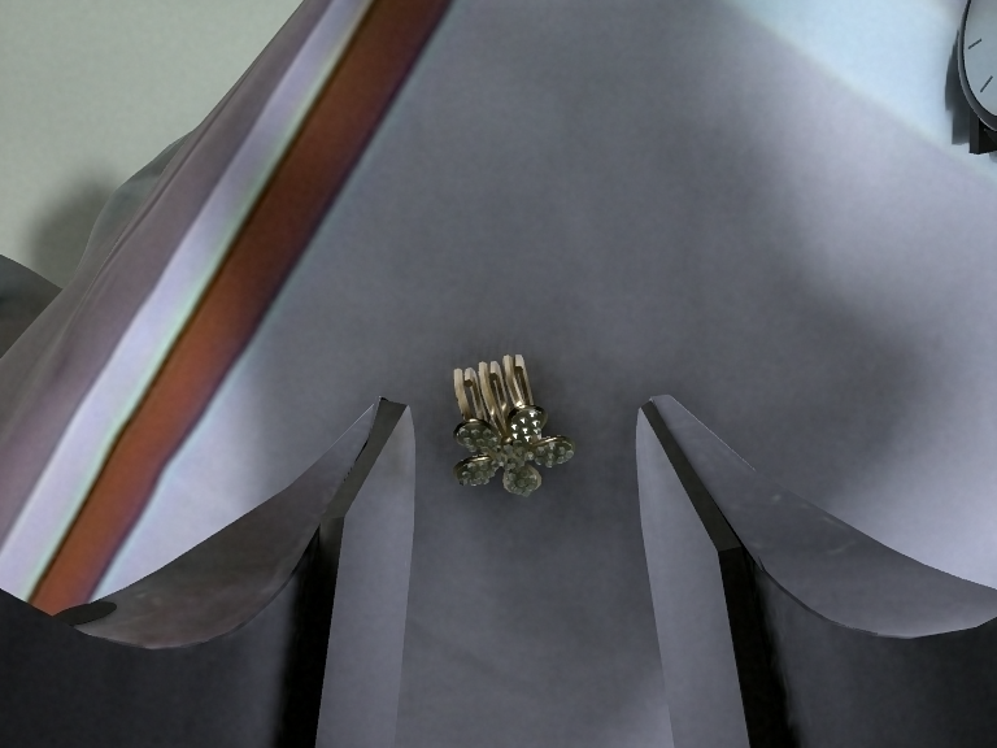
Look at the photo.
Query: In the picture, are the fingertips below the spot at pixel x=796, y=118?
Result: Yes.
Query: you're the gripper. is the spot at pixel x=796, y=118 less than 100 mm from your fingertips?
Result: Yes.
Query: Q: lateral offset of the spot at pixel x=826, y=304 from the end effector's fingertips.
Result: Right 49 mm.
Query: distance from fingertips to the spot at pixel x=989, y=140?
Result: 74 mm.
